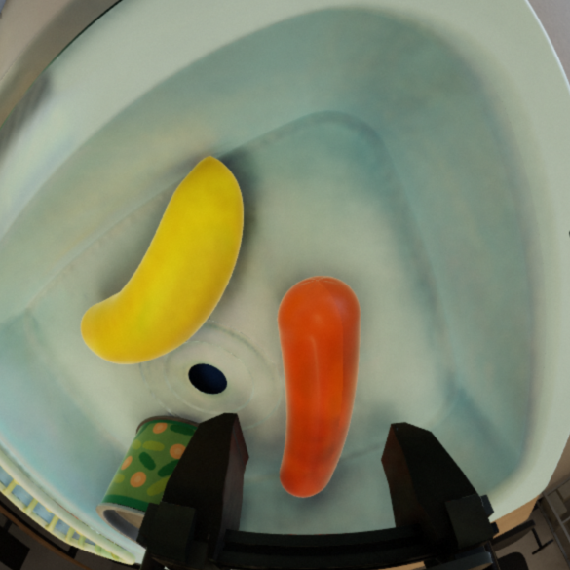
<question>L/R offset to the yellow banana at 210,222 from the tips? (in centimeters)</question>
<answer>left: 2.8</answer>
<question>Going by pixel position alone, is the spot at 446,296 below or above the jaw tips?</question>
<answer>above</answer>
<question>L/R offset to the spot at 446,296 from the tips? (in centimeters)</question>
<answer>right: 4.6</answer>
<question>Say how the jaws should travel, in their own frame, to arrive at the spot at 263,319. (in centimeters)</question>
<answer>left: 1.9, up: 3.4 and forward: 2.9</answer>
